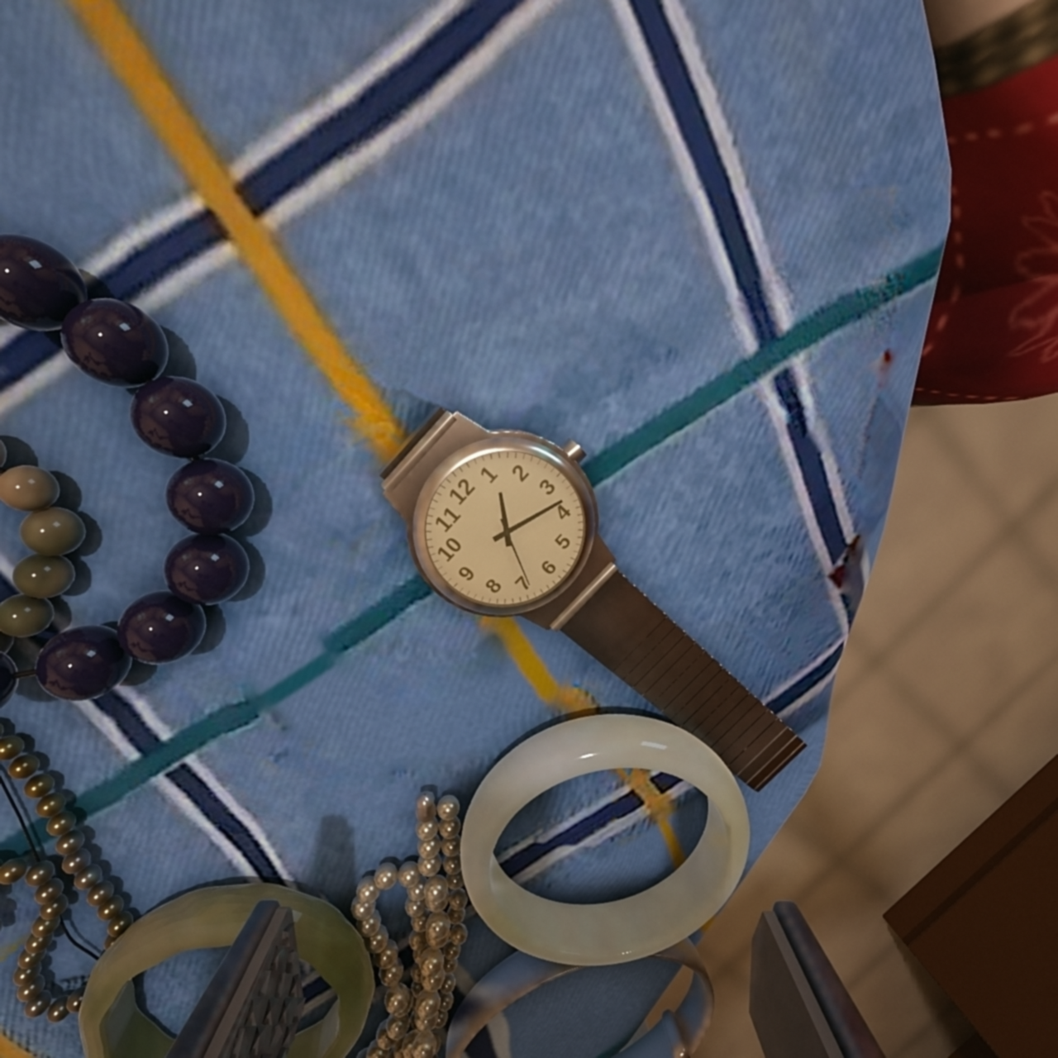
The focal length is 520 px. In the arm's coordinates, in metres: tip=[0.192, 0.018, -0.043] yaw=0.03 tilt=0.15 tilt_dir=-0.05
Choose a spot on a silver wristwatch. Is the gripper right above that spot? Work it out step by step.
Silver wristwatch: pixel (522, 532)
Where the gripper would land: (504, 796)
Gap right in the picture ≈ 0.002 m
Gap up in the picture ≈ 0.075 m
Picture right, in the arm's axes = (cos(yaw), sin(yaw)) = (cos(0.03), sin(0.03)) = (1.000, 0.030)
Picture up, in the arm's axes = (-sin(yaw), cos(yaw)) = (-0.030, 1.000)
Move = gap right · picture right + gap up · picture up = 0.002 · (1.000, 0.030) + 0.075 · (-0.030, 1.000) = (0.000, 0.075) m
Target = tip + move = (0.192, 0.018) + (0.000, 0.075) = (0.192, 0.093) m
Distance to move = √(0.000² + 0.075²) = 0.075 m
Lined up (within 0.02 m)? 0.075 ≥ 0.02, so no
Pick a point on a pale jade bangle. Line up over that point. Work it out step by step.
Pale jade bangle: pixel (728, 836)
Where the gripper would land: (504, 796)
Gap right in the picture ≈ 0.052 m
Gap up in the picture ≈ -0.002 m
Picture right, in the arm's axes = (cos(yaw), sin(yaw)) = (cos(0.03), sin(0.03)) = (1.000, 0.030)
Picture up, in the arm's axes = (-sin(yaw), cos(yaw)) = (-0.030, 1.000)
Move = gap right · picture right + gap up · picture up = 0.052 · (1.000, 0.030) + (-0.002) · (-0.030, 1.000) = (0.052, 0.000) m
Target = tip + move = (0.192, 0.018) + (0.052, 0.000) = (0.244, 0.018) m
Distance to move = √(0.052² + 0.000²) = 0.052 m
Lined up already (within 0.02 m)? 0.052 ≥ 0.02, so no
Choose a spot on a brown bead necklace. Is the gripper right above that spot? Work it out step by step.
Brown bead necklace: pixel (29, 967)
Where the gripper would land: (504, 796)
Gap right in the picture ≈ -0.111 m
Gap up in the picture ≈ -0.028 m
Picture right, in the arm's axes = (cos(yaw), sin(yaw)) = (cos(0.03), sin(0.03)) = (1.000, 0.030)
Picture up, in the arm's axes = (-sin(yaw), cos(yaw)) = (-0.030, 1.000)
Move = gap right · picture right + gap up · picture up = -0.111 · (1.000, 0.030) + (-0.028) · (-0.030, 1.000) = (-0.110, -0.031) m
Target = tip + move = (0.192, 0.018) + (-0.110, -0.031) = (0.082, -0.013) m
Distance to move = √((-0.110)² + (-0.031)²) = 0.114 m
Lined up (within 0.02 m)? 0.114 ≥ 0.02, so no
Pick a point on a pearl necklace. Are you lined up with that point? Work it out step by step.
Pearl necklace: pixel (429, 1014)
Where the gripper would land: (504, 796)
Gap right in the picture ≈ -0.022 m
Gap up in the picture ≈ -0.052 m
Picture right, in the arm's axes = (cos(yaw), sin(yaw)) = (cos(0.03), sin(0.03)) = (1.000, 0.030)
Picture up, in the arm's axes = (-sin(yaw), cos(yaw)) = (-0.030, 1.000)
Move = gap right · picture right + gap up · picture up = -0.022 · (1.000, 0.030) + (-0.052) · (-0.030, 1.000) = (-0.020, -0.053) m
Target = tip + move = (0.192, 0.018) + (-0.020, -0.053) = (0.172, -0.035) m
Distance to move = √((-0.020)² + (-0.053)²) = 0.057 m
Lined up (within 0.02 m)? 0.057 ≥ 0.02, so no
